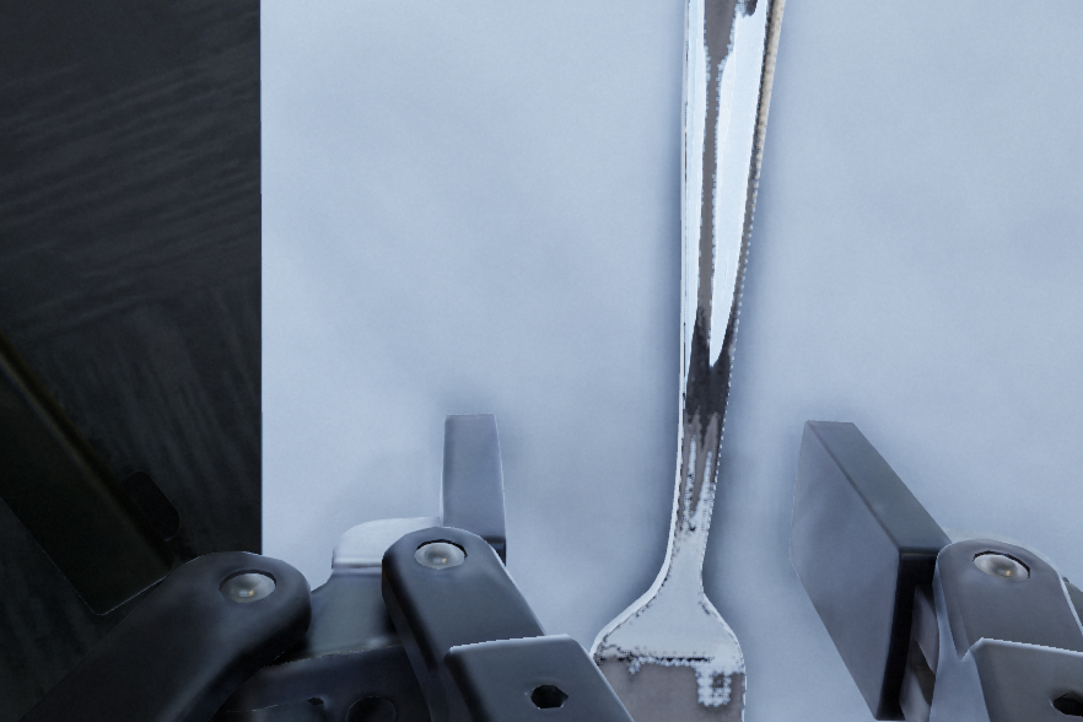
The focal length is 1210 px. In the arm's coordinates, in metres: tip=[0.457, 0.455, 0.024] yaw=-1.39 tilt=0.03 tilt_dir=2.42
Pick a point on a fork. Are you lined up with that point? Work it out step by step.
Fork: at (678, 626)
Going straight down, the gripper lands at: (631, 438)
Error right in the image ≈ 0.009 m
Error up in the image ≈ -0.030 m
Image right, in the arm's axes = (cos(yaw), sin(yaw)) = (cos(-1.39), sin(-1.39)) = (0.180, -0.984)
Image up, in the arm's axes = (-sin(yaw), cos(yaw)) = (0.984, 0.180)
Move = error right × image right + error up × image up = 0.009 × (0.180, -0.984) + (-0.030) × (0.984, 0.180) = (-0.028, -0.014) m
Goal = tip + move = (0.457, 0.455) + (-0.028, -0.014) = (0.429, 0.441) m
Length of the move = √((-0.028)² + (-0.014)²) = 0.031 m
Lined up (within 0.02 m)? 0.031 ≥ 0.02, so no
